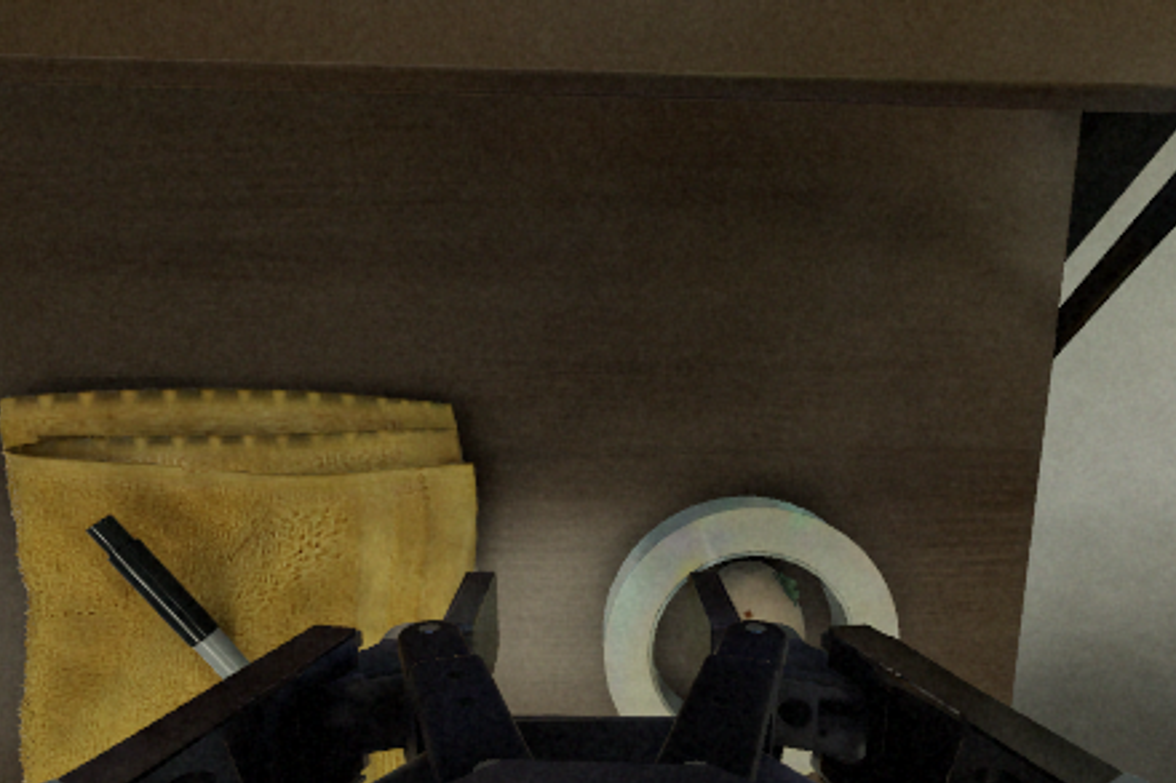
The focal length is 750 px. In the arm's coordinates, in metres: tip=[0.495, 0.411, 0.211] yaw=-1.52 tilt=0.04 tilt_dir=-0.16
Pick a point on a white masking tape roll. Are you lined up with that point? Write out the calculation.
White masking tape roll: pixel (813, 541)
Where the gripper would land: (589, 516)
Offset right in the image ≈ 0.084 m
Offset up in the image ≈ -0.004 m
Image right, in the arm's axes = (cos(yaw), sin(yaw)) = (cos(-1.52), sin(-1.52)) = (0.051, -0.999)
Image up, in the arm's axes = (-sin(yaw), cos(yaw)) = (0.999, 0.051)
Move = offset right × image right + offset up × image up = 0.084 × (0.051, -0.999) + (-0.004) × (0.999, 0.051) = (0.000, -0.084) m
Goal = tip + move = (0.495, 0.411) + (0.000, -0.084) = (0.495, 0.327) m
Distance to move = √(0.000² + (-0.084)²) = 0.084 m
Lined up (within 0.02 m)? 0.084 ≥ 0.02, so no
